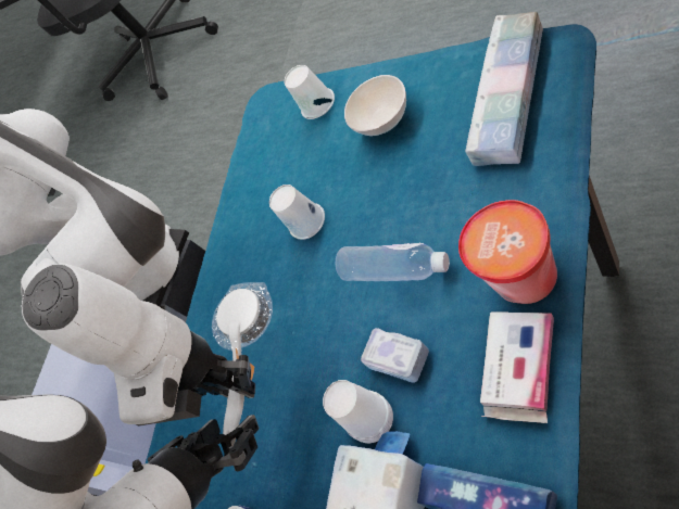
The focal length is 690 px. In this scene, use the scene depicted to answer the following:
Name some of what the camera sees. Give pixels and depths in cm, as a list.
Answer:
- clear plastic bottle (361, 261): 107.9 cm
- white utensil (233, 328): 96.5 cm
- long multicoloured tissue pack (512, 105): 108.7 cm
- beige bowl (371, 115): 127.5 cm
- small box (393, 354): 100.7 cm

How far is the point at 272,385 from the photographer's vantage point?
1122 millimetres

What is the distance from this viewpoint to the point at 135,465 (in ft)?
2.439

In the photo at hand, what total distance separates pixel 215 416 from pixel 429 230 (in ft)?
1.541

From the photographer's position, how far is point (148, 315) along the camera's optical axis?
0.756 meters

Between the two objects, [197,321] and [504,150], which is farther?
[197,321]

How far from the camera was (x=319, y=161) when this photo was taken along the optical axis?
129.9 cm

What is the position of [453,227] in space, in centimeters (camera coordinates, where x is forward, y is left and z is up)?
(109.4, -18.1, 4.3)

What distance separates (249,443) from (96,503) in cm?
19.8

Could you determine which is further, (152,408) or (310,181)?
(310,181)

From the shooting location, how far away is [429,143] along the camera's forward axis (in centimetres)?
119.3

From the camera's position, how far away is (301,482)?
3.347 ft

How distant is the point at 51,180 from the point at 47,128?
0.406 metres

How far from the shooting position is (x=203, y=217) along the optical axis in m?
2.531

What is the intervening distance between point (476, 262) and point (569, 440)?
0.830 ft

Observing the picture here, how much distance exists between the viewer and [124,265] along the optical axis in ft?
2.545

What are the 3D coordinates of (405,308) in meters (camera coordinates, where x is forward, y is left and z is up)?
(1.068, -0.103, -0.084)

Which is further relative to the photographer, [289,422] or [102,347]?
[289,422]
